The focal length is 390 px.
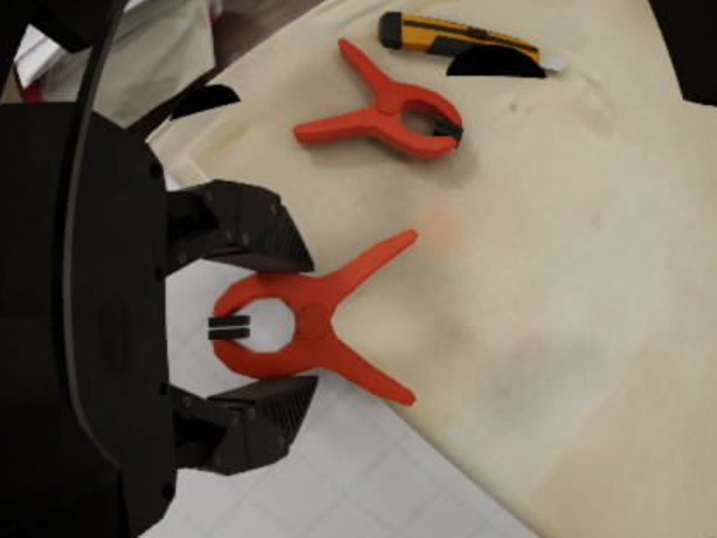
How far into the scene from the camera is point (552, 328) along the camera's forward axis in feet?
0.881

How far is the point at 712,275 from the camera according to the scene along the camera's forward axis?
293mm

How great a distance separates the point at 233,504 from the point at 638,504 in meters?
0.361

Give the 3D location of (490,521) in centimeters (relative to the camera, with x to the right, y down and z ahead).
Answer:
(9.3, 18.8, 23.8)

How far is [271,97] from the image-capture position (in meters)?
0.275

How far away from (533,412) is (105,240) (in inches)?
11.29

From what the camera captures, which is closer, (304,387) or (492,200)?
(304,387)

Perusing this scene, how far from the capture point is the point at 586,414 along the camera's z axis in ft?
0.858

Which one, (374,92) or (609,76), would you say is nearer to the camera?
(374,92)

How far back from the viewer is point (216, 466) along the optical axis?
0.358 feet

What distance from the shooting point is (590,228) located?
0.283 meters

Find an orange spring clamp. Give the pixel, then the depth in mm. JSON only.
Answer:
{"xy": [311, 318], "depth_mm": 195}

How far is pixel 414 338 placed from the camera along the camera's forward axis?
25.9 centimetres

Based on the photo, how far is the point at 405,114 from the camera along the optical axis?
0.281 meters

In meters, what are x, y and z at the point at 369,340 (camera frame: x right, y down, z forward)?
(0.007, 0.047, 0.257)

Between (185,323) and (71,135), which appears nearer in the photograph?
(71,135)

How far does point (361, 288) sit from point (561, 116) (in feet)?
0.752

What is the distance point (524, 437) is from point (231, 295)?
8.97 inches
